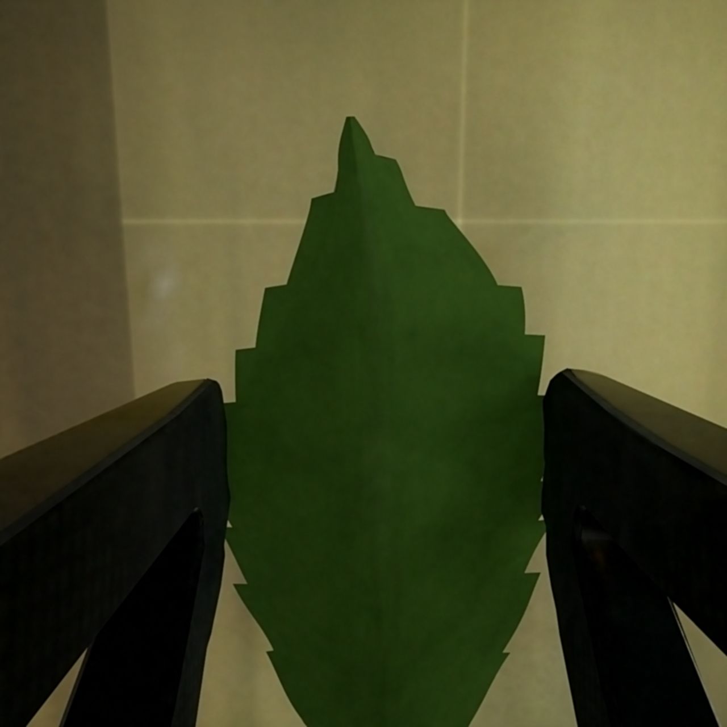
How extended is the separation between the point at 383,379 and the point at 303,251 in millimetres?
14

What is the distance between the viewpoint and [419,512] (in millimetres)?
72

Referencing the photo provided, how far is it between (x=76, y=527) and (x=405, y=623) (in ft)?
0.145

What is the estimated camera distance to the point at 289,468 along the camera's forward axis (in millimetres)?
74

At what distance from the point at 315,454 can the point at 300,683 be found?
1.11 inches

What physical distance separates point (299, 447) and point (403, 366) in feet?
0.046

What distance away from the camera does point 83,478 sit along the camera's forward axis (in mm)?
41

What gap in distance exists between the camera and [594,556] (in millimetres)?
65

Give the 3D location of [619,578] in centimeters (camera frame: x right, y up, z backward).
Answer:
(2.3, -1.9, -6.4)

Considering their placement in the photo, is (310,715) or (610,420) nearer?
(610,420)

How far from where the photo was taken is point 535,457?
78 mm

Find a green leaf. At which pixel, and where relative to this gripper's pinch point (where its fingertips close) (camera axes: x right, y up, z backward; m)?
(389, 528), offset (0.000, -0.010, 0.007)

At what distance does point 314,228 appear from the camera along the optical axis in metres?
0.066

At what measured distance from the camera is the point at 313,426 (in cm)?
7.1

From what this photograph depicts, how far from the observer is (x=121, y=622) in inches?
2.41

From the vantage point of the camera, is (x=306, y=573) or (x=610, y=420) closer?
(x=610, y=420)

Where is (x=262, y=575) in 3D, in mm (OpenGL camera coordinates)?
(-11, -24, -80)
